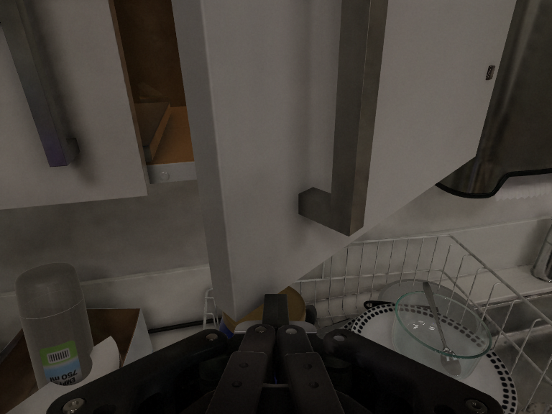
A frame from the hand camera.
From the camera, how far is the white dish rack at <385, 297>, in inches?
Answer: The camera is 30.7 inches from the white dish rack at <385, 297>.
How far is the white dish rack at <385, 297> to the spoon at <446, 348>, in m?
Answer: approx 0.211 meters
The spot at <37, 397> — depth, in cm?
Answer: Around 51.5 centimeters.
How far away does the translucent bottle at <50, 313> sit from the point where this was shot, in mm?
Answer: The depth is 519 millimeters.
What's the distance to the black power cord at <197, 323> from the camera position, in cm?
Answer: About 76.9 centimeters.
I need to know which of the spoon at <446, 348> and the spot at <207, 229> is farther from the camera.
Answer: The spoon at <446, 348> is farther.
